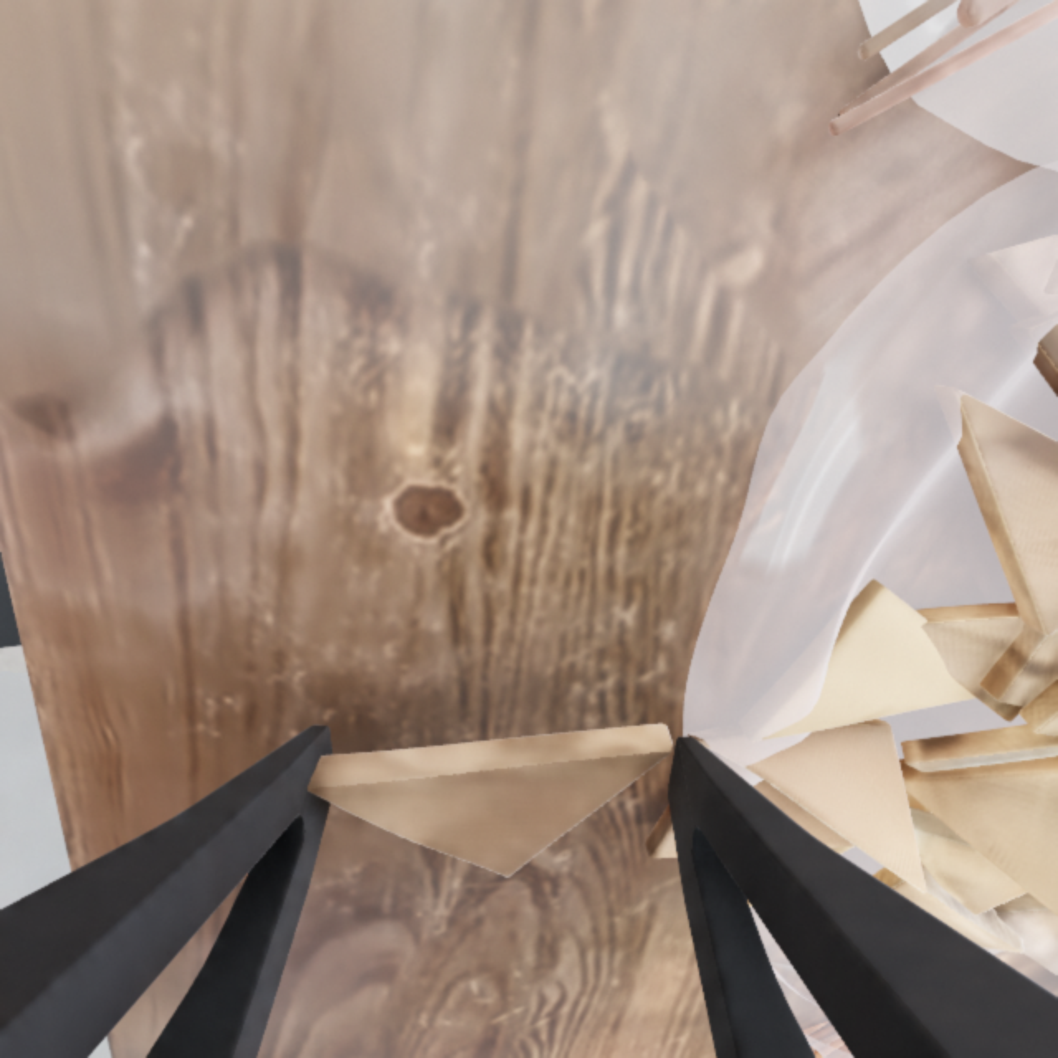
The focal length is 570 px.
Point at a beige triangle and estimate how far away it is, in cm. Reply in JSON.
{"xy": [867, 782], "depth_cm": 14.2}
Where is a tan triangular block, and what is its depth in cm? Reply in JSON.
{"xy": [417, 797], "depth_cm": 9.6}
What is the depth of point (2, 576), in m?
0.631
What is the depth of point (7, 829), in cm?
71.0
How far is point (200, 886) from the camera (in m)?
0.063
